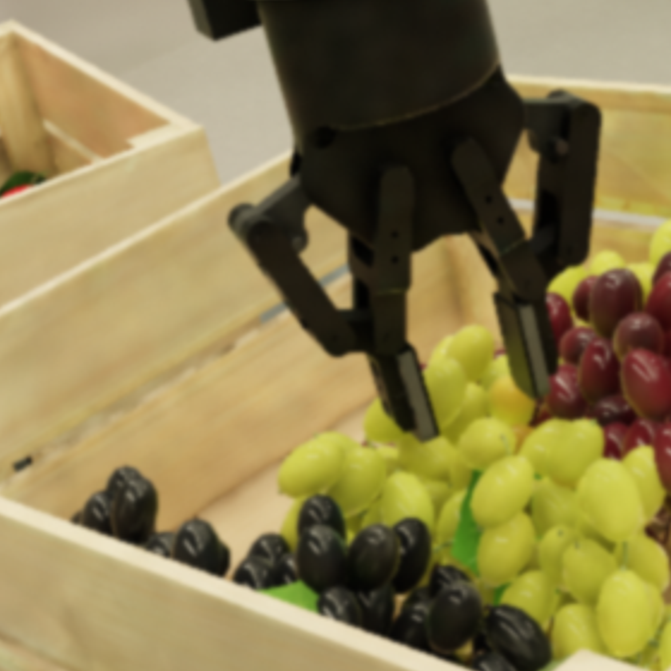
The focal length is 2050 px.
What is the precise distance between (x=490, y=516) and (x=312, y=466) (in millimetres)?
68

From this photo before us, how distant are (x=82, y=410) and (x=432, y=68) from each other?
298 mm

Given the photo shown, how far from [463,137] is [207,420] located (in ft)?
0.937

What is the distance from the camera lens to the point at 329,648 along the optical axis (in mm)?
567

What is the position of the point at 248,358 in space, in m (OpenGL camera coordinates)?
(-0.041, -0.011, -0.952)

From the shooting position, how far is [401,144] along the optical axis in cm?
69.4

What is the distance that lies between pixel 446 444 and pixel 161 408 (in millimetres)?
180

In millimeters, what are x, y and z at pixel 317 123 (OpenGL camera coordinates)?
(-6, 70, -676)

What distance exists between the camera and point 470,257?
40.05 inches

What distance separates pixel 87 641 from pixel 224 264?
0.940 feet

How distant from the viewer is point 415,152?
27.42 inches

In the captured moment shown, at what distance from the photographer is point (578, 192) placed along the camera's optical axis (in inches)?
28.32

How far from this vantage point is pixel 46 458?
0.890 metres

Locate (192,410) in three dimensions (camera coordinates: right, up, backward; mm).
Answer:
(-65, -34, -935)

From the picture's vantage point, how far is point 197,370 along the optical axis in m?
0.935

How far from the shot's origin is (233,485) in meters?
0.957

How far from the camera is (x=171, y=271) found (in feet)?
3.004
